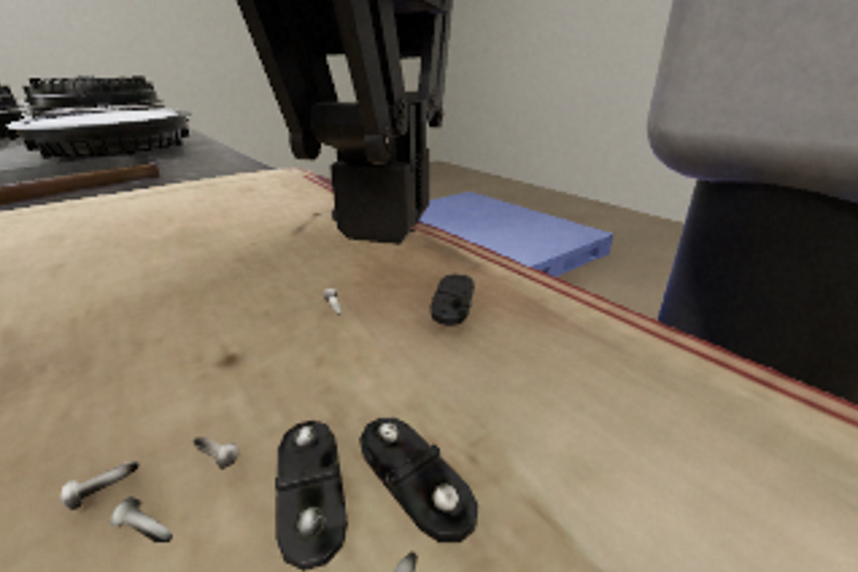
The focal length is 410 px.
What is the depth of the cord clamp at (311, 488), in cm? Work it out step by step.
Actual size: about 2.2 cm
Edges: (311, 420), (311, 569)
Apparent size = 569 - 420 = 149 px
Distance from the camera = focal length * actual size / apparent size = 410 * 2.2 / 149 = 6.1 cm
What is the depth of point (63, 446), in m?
0.07
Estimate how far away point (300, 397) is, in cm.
8.1
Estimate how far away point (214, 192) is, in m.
0.22
